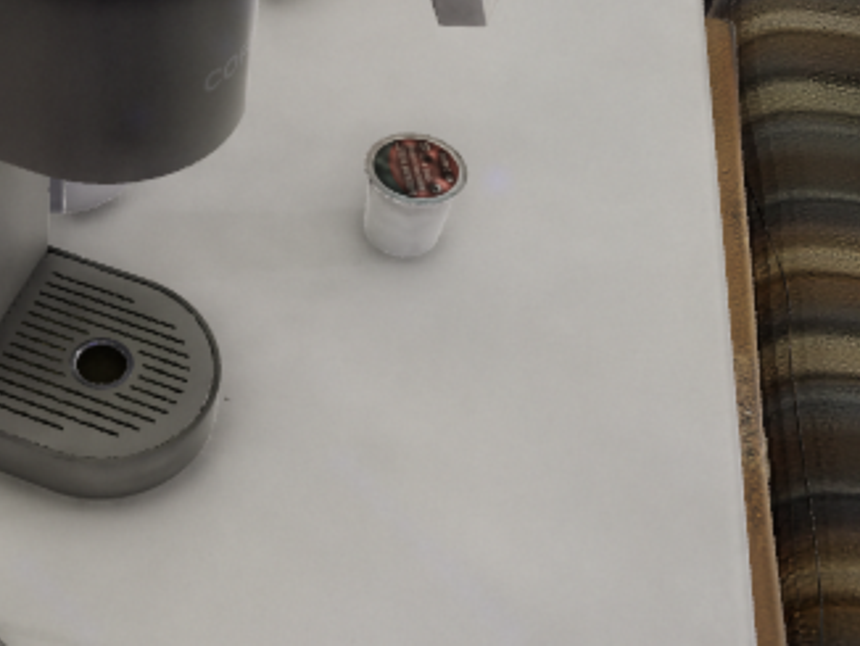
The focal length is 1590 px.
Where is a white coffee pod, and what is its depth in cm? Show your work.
Position in the image: (428, 180)
Opposite edges: (415, 132), (415, 255)
Size in pixels = 255 - 132 = 123 px
Actual size: about 6.1 cm
Depth = focal length * actual size / size in pixels = 1590 * 6.1 / 123 = 78.9 cm
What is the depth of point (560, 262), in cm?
79.9
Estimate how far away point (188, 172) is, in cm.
82.6
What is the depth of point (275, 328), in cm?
75.8
